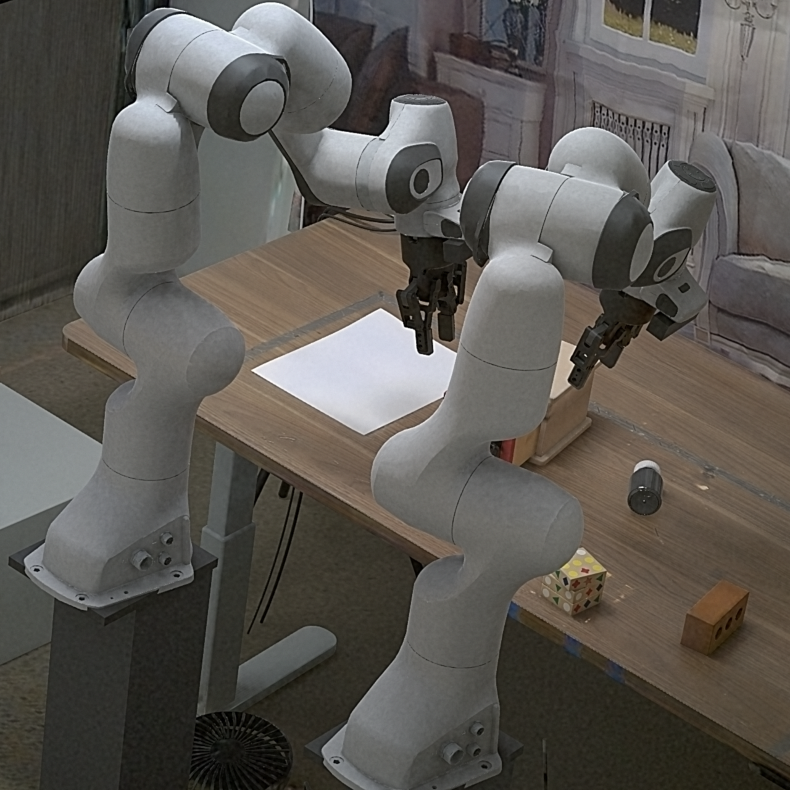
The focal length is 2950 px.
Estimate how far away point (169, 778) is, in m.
3.916
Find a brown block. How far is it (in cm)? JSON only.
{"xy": [697, 629], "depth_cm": 371.0}
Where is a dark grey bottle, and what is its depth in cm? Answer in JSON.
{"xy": [651, 494], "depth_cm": 395.9}
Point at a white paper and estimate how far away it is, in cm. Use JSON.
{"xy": [374, 382], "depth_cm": 419.4}
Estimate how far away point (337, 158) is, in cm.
374.7
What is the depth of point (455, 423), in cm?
325.2
